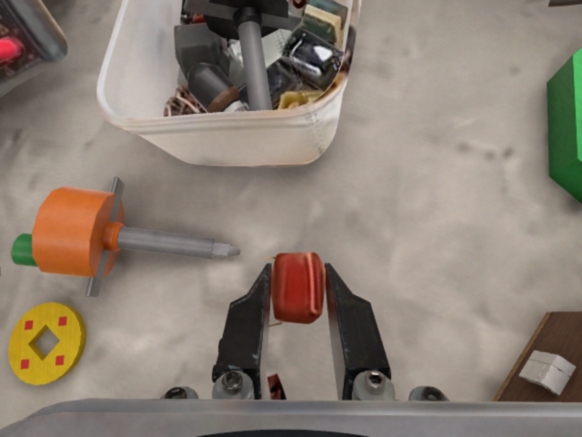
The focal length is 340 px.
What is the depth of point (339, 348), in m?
0.103
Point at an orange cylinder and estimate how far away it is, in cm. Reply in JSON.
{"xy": [91, 248], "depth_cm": 16.9}
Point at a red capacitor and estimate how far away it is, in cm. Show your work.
Position in the image: (296, 279)
Edge pixels: (295, 252), (295, 323)
Size in the image = 323 - 252 = 71 px
True size: about 2.9 cm
Distance = focal length * true size / size in the image = 340 * 2.9 / 71 = 13.9 cm
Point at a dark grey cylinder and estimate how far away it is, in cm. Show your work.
Position in the image: (205, 88)
Edge pixels: (199, 103), (228, 79)
Size in the image = sqrt((228 - 199)^2 + (103 - 79)^2) = 38 px
True size: about 2.0 cm
Distance = focal length * true size / size in the image = 340 * 2.0 / 38 = 17.9 cm
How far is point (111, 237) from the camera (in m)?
0.182
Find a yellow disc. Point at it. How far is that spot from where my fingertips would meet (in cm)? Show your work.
Where the fingertips would meet: pixel (298, 266), depth: about 15.0 cm
Yellow disc: pixel (51, 370), depth: about 19.1 cm
Forward = object depth - fingertip depth = 19.1 - 15.0 = 4.1 cm
Right of the fingertips: about -13.6 cm
Down from the fingertips: about 6.3 cm
Straight-line distance = sqrt(forward^2 + right^2 + down^2) = sqrt(4.1^2 + (-13.6)^2 + 6.3^2) = 15.5 cm
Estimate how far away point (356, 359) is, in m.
0.094
